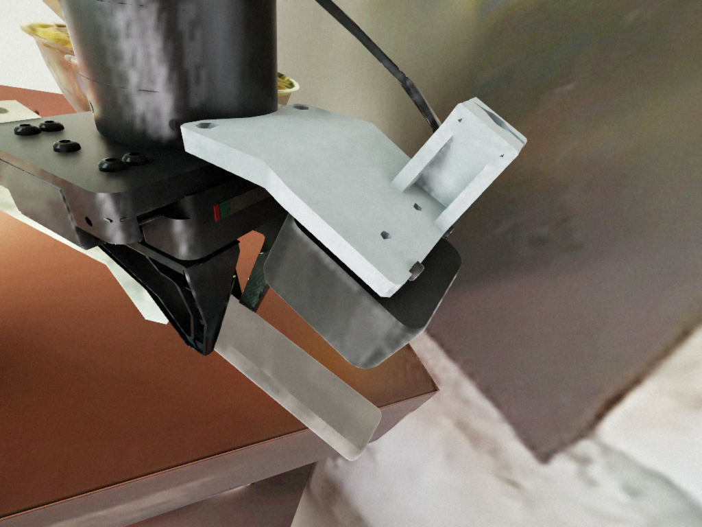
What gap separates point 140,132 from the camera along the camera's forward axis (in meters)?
0.096

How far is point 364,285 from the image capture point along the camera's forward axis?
3.05 inches

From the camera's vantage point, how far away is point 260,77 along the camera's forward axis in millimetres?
103

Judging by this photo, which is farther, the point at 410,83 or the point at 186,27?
the point at 410,83

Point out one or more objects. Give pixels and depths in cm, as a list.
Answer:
- cleaver [347, 410]: 15.7 cm

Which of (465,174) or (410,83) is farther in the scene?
(410,83)

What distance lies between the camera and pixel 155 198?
3.27 inches

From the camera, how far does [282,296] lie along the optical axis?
91 millimetres

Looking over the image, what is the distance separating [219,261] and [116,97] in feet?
0.166

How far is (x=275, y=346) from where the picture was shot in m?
0.168

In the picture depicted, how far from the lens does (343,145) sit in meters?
0.096

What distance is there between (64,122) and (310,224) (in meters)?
0.094

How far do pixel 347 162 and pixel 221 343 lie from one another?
0.111 m

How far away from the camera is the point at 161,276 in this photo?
14.9cm

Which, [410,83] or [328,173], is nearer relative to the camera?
[328,173]

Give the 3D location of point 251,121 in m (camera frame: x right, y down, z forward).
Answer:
(-0.028, -0.040, 0.100)

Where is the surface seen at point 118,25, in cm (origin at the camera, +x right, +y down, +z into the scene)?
(-5.4, -5.6, 8.2)

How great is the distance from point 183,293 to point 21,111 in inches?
9.20
